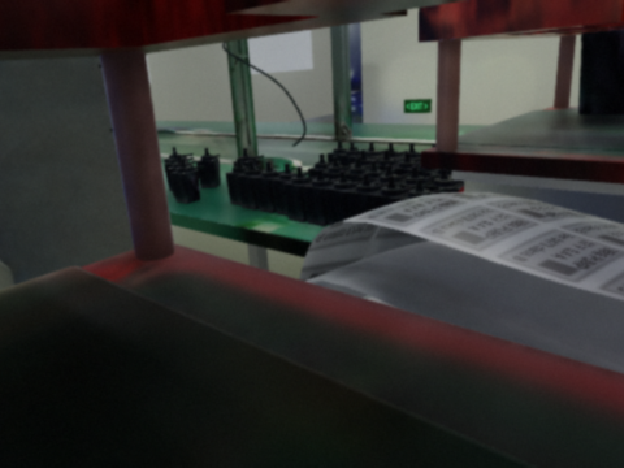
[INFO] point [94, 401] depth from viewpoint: 0.068 metres.
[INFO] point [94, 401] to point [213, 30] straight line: 0.060 metres.
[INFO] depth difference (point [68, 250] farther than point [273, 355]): 0.516 metres.
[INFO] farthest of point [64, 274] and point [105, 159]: Point [105, 159].
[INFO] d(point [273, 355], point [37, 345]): 0.042 metres.
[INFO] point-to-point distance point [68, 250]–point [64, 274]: 0.536 metres.
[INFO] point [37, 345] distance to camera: 0.084 metres.
